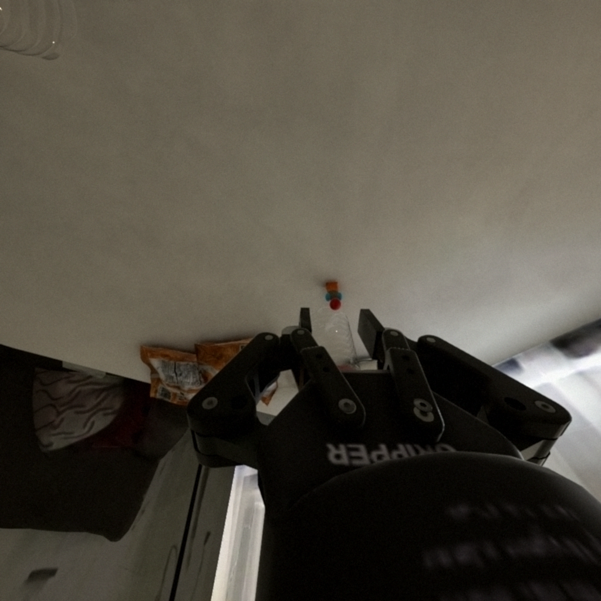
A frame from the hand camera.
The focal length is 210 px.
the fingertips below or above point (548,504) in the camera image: Above.
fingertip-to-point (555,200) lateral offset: 22.2 centimetres to the right.
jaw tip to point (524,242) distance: 24.4 centimetres.
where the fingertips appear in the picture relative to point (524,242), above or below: Below.
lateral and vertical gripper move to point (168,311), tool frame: 21.4 centimetres to the left; 4.9 centimetres down.
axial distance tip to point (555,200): 7.0 centimetres.
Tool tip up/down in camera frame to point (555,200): Up.
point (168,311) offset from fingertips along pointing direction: 12.2 centimetres.
